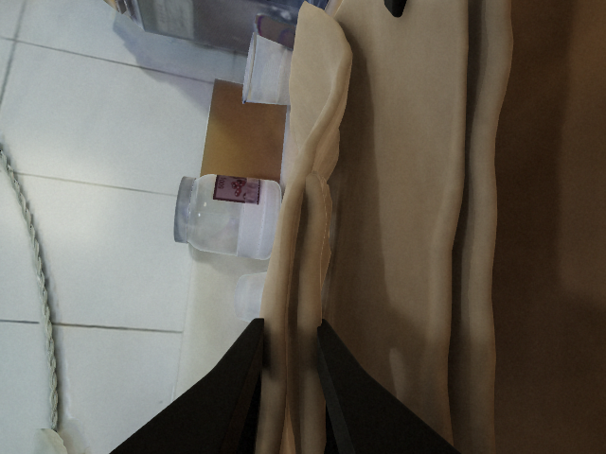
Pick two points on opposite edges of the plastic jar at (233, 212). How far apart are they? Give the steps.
True size ≈ 13.2 cm
Opposite edges: (228, 254), (239, 177)
Size in the image = √((239 - 228)² + (254 - 177)²) = 78 px
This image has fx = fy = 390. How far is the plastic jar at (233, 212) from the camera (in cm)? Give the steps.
Distance = focal length · true size / size in the image = 390 · 13.2 / 78 = 66.0 cm
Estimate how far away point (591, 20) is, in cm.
14.3
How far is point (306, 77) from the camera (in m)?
0.28
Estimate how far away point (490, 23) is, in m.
0.11
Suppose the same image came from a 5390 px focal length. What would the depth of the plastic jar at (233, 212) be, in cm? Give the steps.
Distance = focal length · true size / size in the image = 5390 · 13.2 / 78 = 912.2 cm
